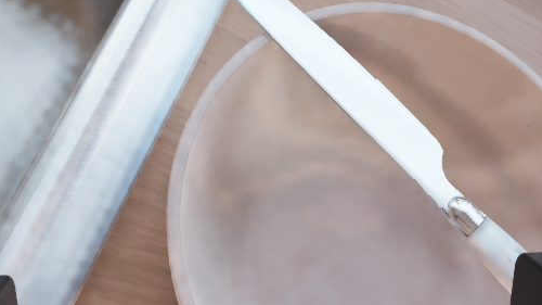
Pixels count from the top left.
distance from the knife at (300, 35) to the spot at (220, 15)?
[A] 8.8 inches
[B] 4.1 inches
B
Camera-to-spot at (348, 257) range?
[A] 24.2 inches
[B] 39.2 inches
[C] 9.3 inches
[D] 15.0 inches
D
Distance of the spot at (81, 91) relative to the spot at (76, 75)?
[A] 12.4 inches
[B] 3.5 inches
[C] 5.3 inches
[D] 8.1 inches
D
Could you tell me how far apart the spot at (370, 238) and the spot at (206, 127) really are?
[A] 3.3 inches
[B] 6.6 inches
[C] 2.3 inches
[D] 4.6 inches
D
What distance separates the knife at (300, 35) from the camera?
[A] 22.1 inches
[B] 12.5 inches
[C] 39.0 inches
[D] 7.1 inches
B
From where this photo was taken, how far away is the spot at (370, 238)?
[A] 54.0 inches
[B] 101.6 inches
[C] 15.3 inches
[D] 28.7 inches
C
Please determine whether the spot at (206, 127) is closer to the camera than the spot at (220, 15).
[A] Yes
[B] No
A
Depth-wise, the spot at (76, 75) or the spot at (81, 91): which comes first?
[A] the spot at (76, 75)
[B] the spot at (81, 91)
B
